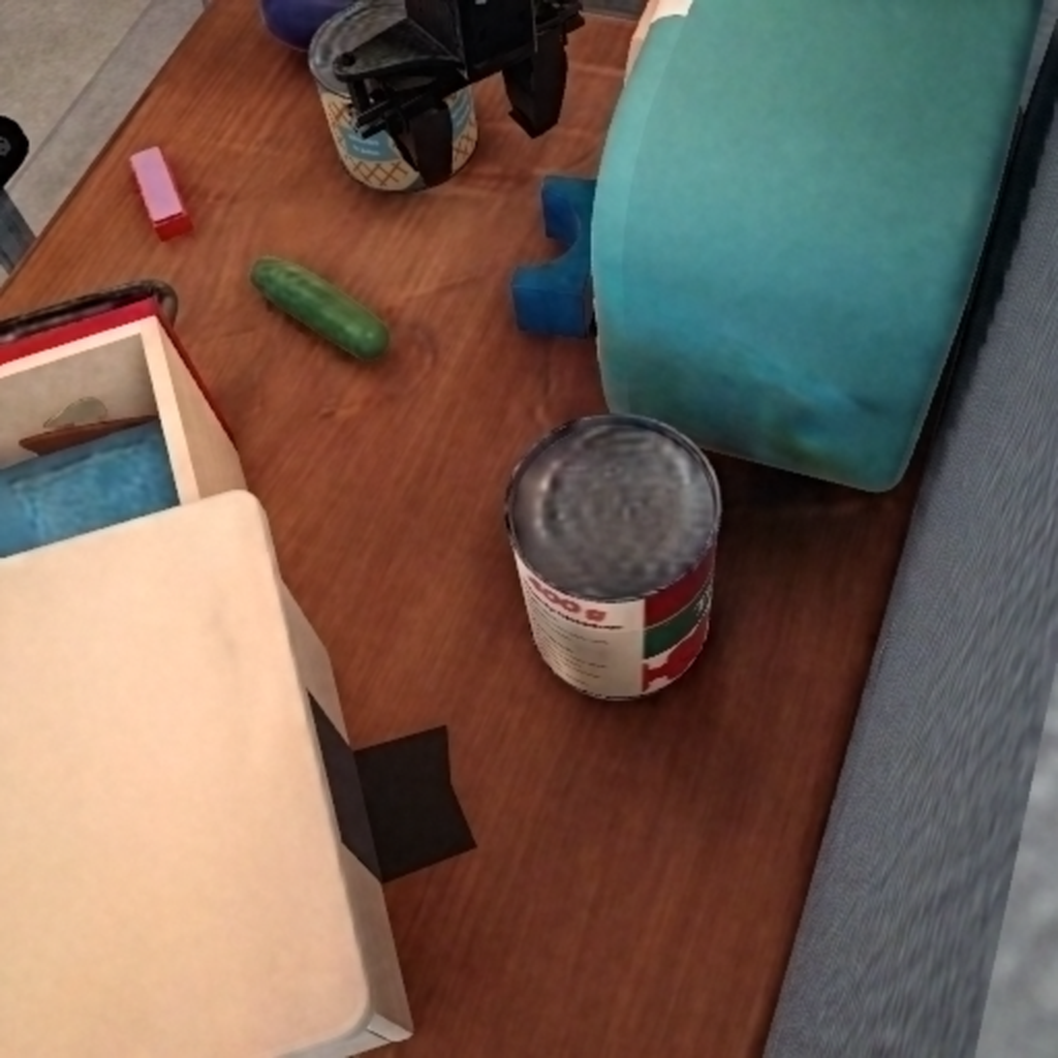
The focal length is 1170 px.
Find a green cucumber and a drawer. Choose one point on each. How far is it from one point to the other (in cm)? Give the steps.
Green cucumber: at (346, 323), depth ≈ 46.9 cm
Drawer: at (87, 393), depth ≈ 40.4 cm
Difference in the image plane ≈ 8.6 cm
Depth difference = 46.9 - 40.4 = 6.5 cm
Straight-line distance = √(difference in the image plane² + depth difference²) = √(8.6² + 6.5²) = 10.8 cm
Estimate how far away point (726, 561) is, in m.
0.42
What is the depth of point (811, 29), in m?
0.33
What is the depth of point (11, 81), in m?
1.62
